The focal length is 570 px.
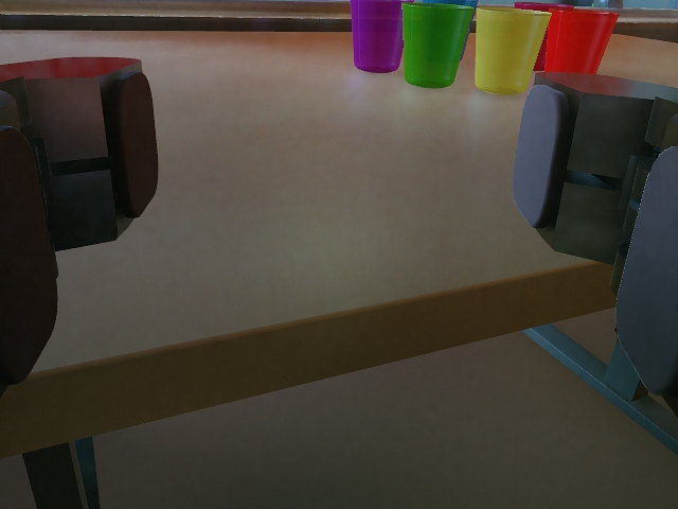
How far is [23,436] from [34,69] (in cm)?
12.7

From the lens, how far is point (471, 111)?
0.54 m

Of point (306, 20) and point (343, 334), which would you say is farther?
point (306, 20)

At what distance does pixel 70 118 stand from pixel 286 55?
0.74 meters

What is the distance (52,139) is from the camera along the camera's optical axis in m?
0.11

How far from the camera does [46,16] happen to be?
36.90 inches

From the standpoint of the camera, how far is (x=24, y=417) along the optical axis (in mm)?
183

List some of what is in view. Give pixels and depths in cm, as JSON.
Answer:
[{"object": "yellow plastic cup", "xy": [506, 46], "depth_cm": 59.0}, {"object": "green plastic cup", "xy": [446, 36], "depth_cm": 60.0}]

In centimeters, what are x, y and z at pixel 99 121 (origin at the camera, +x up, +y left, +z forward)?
(2.6, 4.6, 11.0)

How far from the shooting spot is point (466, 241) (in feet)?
0.93

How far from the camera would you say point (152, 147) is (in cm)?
13.9

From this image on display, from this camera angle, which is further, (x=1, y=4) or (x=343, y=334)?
(x=1, y=4)

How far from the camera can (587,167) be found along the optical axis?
11.3 cm

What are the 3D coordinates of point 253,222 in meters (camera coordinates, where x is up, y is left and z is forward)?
(0.016, 0.043, 0.291)

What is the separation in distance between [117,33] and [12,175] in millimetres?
976

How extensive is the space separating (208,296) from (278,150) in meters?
0.20

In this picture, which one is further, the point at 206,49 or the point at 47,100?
the point at 206,49

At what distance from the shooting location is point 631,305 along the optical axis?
0.08 m
